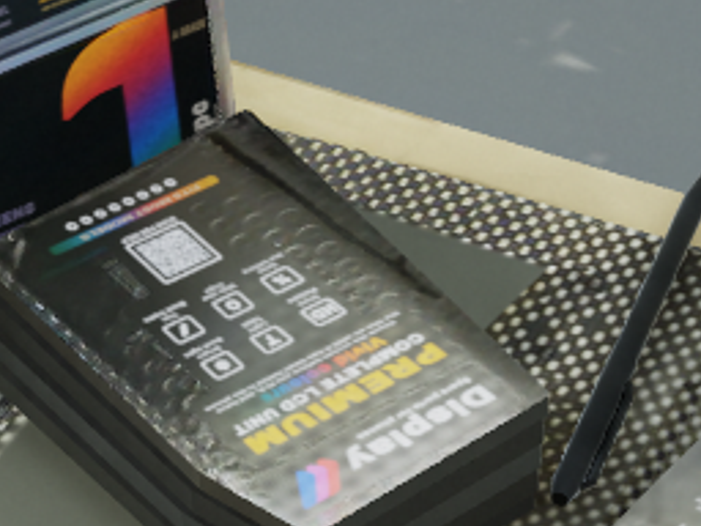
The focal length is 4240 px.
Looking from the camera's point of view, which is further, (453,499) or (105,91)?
(105,91)

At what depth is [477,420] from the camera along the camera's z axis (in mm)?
1328

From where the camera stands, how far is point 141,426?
134.3 cm

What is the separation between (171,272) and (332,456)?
0.345 ft

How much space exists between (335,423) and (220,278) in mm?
81

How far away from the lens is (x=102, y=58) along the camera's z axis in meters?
1.42

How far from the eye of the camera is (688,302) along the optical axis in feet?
4.73

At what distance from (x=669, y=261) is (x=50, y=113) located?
216 millimetres

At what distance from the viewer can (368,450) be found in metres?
1.32

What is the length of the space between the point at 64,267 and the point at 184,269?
1.57 inches

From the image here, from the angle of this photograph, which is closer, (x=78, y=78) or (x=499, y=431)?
(x=499, y=431)

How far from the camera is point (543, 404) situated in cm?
133.5

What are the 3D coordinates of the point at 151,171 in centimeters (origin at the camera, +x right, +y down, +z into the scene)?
(-6.7, -3.1, 143.1)

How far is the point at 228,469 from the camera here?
51.91 inches

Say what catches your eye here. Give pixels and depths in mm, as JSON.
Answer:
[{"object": "black pen", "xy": [587, 434], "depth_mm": 1379}]

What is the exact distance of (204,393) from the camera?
1.35 meters

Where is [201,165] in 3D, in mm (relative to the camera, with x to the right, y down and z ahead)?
(-50, -33, 1431)
